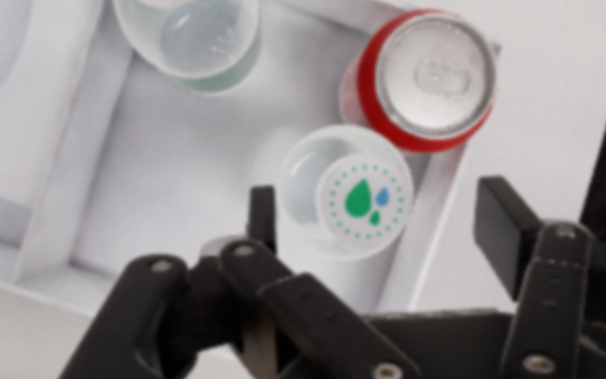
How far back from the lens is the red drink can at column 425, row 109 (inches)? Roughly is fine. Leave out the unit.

12

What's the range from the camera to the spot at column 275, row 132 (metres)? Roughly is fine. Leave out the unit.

0.41

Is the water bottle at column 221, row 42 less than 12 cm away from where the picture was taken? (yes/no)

No

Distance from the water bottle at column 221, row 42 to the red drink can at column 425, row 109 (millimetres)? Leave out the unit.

94

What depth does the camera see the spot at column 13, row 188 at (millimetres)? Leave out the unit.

338

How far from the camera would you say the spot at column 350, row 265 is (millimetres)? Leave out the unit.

419

